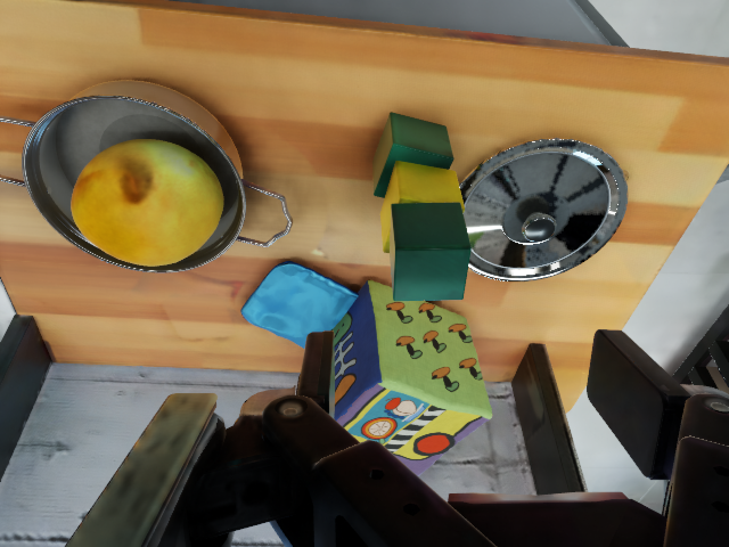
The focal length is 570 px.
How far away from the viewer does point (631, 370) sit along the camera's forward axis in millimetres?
138

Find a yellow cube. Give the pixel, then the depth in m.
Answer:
(440, 187), 0.248 m

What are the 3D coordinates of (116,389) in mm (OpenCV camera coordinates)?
(-168, 79, 389)

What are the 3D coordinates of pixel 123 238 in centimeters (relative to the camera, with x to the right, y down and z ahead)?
(-10.3, -1.5, 24.5)

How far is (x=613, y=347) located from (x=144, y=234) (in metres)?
0.190

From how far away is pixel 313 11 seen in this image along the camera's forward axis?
27.6 cm

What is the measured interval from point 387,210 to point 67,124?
158 millimetres

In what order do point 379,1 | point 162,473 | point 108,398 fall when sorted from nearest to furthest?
point 162,473
point 379,1
point 108,398

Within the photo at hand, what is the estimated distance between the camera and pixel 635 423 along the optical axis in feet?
0.447

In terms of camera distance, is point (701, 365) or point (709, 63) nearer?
point (709, 63)

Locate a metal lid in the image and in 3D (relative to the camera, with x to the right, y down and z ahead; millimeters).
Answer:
[517, 207], at (83, -35, 310)

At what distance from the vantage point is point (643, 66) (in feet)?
0.856

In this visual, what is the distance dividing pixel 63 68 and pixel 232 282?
14.5 centimetres

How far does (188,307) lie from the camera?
1.193 ft

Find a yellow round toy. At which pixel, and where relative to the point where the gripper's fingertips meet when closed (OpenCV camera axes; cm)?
[122,207], offset (-12.9, -4.8, 7.1)

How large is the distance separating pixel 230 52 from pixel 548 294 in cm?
23.5

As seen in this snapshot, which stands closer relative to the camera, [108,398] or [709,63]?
[709,63]

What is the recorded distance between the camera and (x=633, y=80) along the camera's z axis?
0.871ft

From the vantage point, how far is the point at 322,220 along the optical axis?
1.044ft

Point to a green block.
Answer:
[417,258]

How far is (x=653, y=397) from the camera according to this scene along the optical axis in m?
0.128
